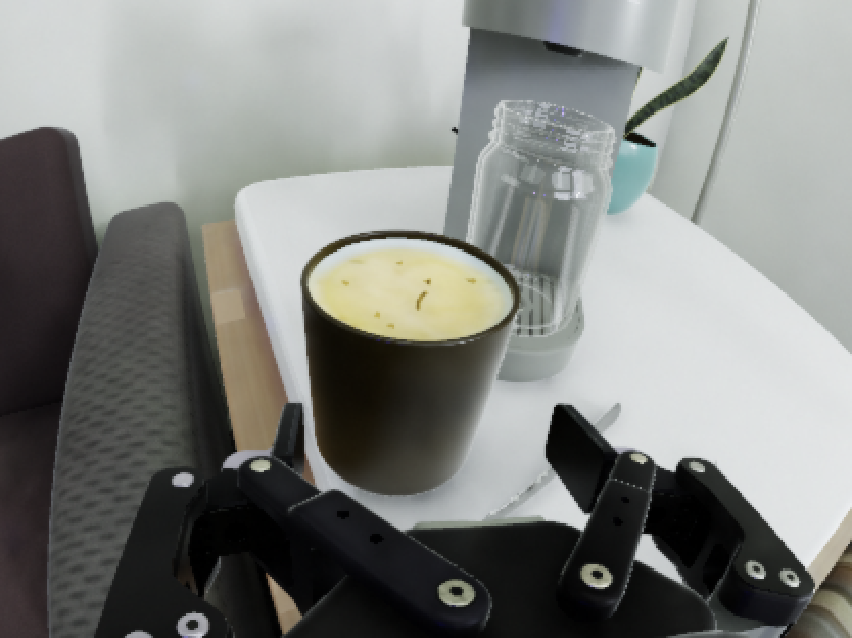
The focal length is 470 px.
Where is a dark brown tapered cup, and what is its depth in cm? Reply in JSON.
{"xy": [405, 369], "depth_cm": 16.0}
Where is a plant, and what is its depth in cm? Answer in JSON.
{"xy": [636, 148], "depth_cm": 42.2}
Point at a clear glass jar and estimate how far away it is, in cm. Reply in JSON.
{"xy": [534, 238], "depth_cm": 22.5}
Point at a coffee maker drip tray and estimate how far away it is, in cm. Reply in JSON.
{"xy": [556, 360], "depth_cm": 27.5}
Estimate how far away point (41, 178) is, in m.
0.44
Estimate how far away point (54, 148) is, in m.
0.44
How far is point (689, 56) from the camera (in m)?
0.73
